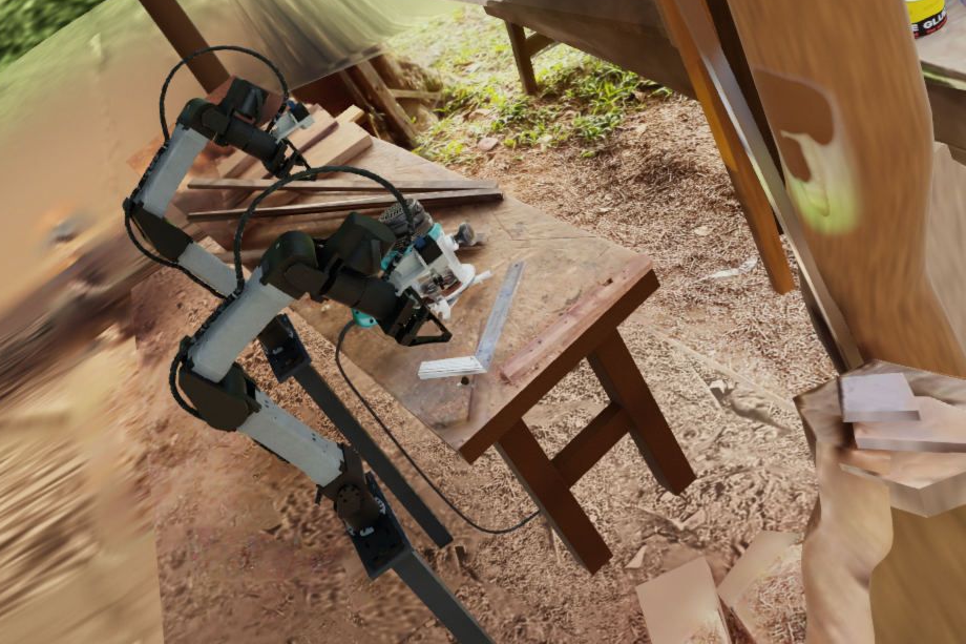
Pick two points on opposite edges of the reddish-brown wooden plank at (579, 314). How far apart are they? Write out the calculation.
Physical size ≈ 34.0 cm
Edges: (505, 375), (649, 257)
Size in pixels = √((649 − 505)² + (375 − 257)²) = 186 px
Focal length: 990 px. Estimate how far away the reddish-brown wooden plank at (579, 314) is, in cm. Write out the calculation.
Distance = focal length × physical size / size in pixels = 990 × 34.0 / 186 = 181.0 cm
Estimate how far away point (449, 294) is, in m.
1.96
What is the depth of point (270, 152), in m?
2.00
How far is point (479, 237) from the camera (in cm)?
210.8
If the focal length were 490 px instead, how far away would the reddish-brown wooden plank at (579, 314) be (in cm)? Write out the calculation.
Distance = focal length × physical size / size in pixels = 490 × 34.0 / 186 = 89.6 cm
